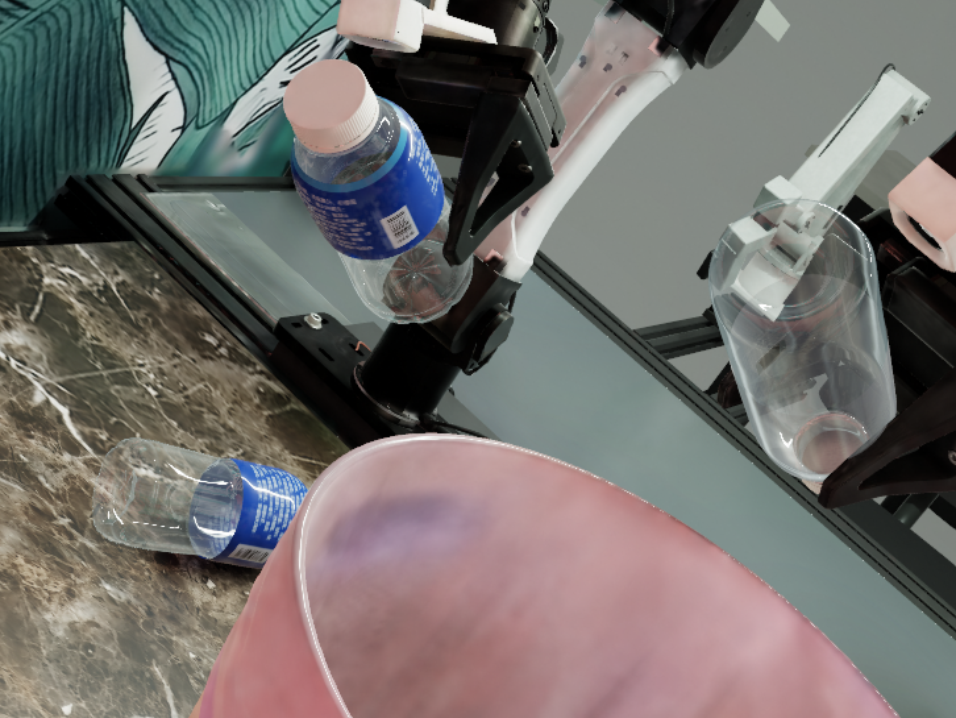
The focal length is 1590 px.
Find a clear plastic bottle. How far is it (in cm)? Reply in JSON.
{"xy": [346, 196], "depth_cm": 68.7}
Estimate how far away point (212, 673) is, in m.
0.48
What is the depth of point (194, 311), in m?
1.18
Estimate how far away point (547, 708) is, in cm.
62.8
